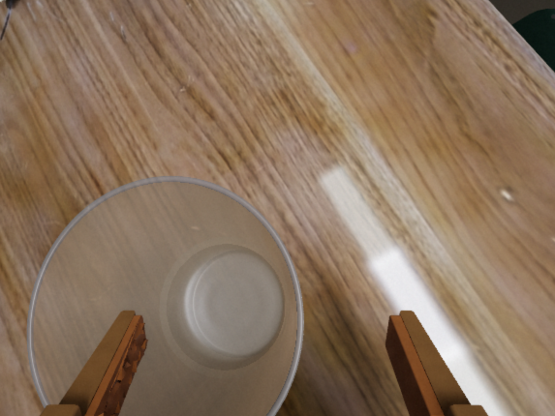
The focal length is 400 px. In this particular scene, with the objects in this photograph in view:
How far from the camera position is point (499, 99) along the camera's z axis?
0.743 feet

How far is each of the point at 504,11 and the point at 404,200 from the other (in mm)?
1220

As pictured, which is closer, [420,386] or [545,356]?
[420,386]

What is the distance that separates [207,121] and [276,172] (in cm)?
5.7

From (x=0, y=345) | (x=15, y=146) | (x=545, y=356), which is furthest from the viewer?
(x=15, y=146)

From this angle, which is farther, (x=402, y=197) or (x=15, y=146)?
(x=15, y=146)

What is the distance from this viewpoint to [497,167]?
0.22m

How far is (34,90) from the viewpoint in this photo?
0.915 feet

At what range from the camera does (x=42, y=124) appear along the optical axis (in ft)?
0.89

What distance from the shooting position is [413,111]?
0.23m

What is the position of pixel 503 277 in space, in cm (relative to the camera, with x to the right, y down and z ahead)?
(11.9, 3.6, 20.9)

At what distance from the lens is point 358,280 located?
0.22 meters

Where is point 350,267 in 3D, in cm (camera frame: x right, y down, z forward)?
(4.1, 3.3, 22.2)

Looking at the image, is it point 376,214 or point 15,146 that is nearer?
point 376,214

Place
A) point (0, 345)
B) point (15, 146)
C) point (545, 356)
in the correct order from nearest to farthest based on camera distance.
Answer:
point (545, 356) < point (0, 345) < point (15, 146)

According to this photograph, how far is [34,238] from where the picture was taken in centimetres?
25.7

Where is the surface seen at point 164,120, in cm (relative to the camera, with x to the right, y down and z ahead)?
(-7.4, -5.7, 25.8)

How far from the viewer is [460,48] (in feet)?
0.77

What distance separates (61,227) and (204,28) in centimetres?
16.2

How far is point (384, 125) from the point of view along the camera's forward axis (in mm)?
234

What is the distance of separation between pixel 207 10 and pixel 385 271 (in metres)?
0.21

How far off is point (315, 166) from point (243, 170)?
44mm

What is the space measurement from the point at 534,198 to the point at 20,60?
348mm
